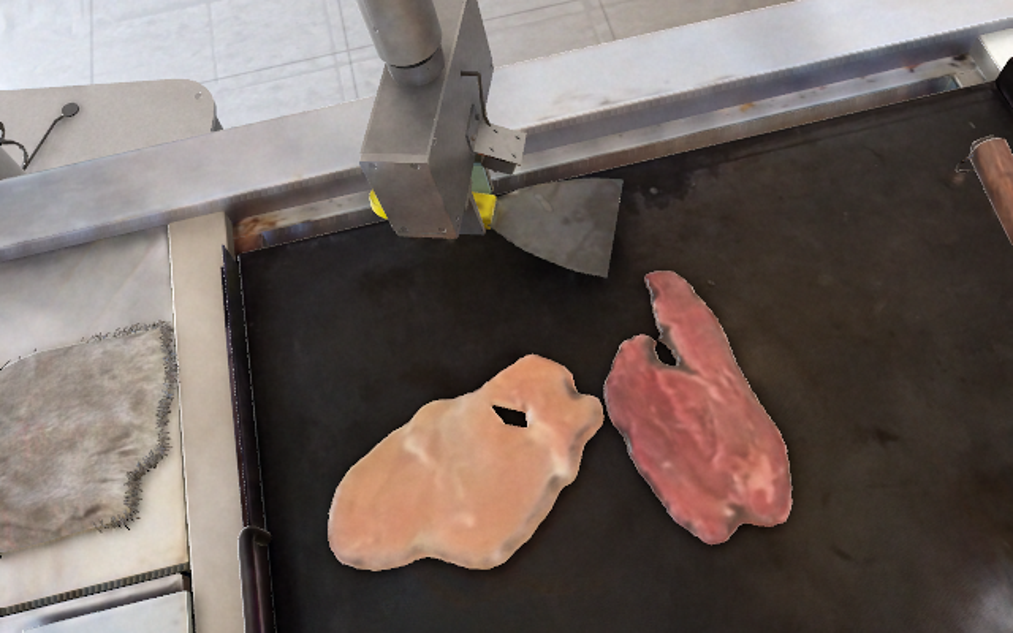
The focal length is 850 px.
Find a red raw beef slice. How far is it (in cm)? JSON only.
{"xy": [675, 431], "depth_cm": 60.8}
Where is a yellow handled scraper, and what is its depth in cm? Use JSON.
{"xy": [570, 230], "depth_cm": 66.3}
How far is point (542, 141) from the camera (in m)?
0.749
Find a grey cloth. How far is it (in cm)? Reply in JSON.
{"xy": [57, 418], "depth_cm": 64.2}
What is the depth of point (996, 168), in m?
0.508
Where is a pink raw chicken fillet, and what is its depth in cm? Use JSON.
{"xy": [466, 481], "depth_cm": 59.9}
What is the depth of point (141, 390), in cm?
65.0
